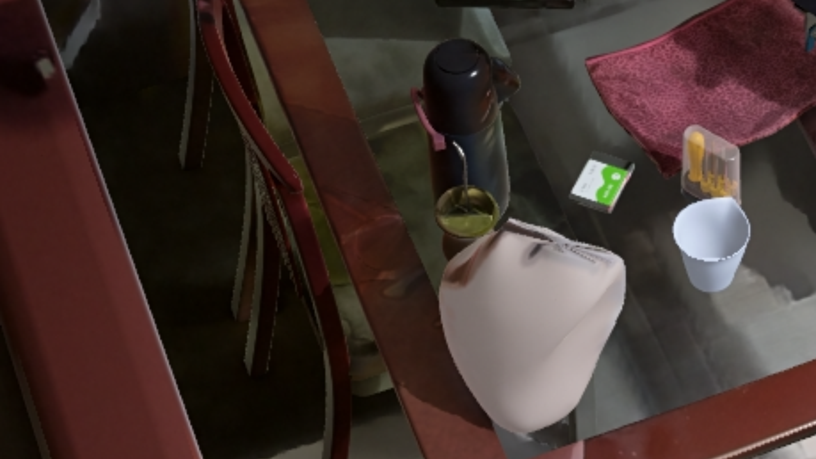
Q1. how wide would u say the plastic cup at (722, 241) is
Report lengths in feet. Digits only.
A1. 0.3

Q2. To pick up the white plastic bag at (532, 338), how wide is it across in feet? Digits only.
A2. 0.8

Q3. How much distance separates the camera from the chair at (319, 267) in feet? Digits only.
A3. 13.6

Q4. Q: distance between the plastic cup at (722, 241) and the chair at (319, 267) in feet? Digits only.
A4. 2.0

